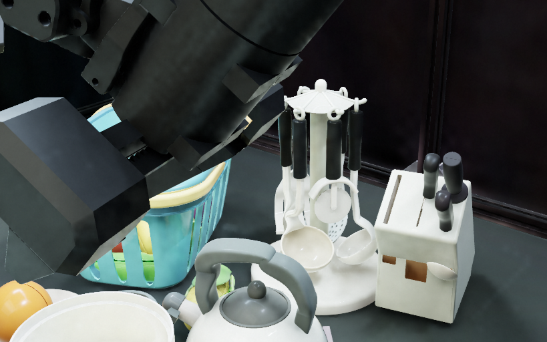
The vector from the kitchen utensil at pixel (367, 246) to the kettle lid at pixel (275, 308) has a length of 15.9 cm.
The real-world distance between the spot at pixel (313, 236) and the toy ladle at pixel (304, 238) is approximately 0.9 cm.
The range from the camera to the kitchen utensil at pixel (367, 246) is 69.0 cm.
